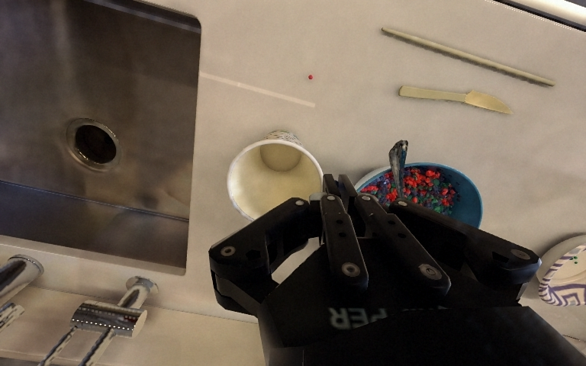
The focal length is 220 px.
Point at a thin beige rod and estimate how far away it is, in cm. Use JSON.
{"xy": [432, 45], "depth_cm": 24.5}
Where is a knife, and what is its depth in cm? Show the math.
Location: (487, 102)
Endpoints: (400, 87), (504, 104)
Apparent size = sqrt((504 - 400)**2 + (104 - 87)**2) = 105 px
Physical size ~ 13.4 cm
Depth = focal length * physical size / apparent size = 220 * 13.4 / 105 = 28.1 cm
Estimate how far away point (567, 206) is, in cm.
33.7
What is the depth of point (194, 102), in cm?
42.9
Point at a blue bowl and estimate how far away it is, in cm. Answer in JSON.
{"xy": [459, 211], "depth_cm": 29.2}
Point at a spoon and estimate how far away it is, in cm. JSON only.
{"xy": [396, 168], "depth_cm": 23.2}
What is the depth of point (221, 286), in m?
0.085
